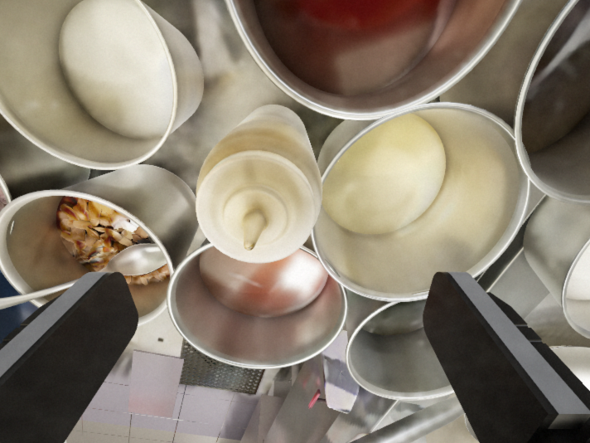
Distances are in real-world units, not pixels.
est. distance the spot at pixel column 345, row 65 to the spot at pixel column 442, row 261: 0.190 m
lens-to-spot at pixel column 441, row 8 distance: 0.191 m
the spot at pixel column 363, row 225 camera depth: 0.316 m
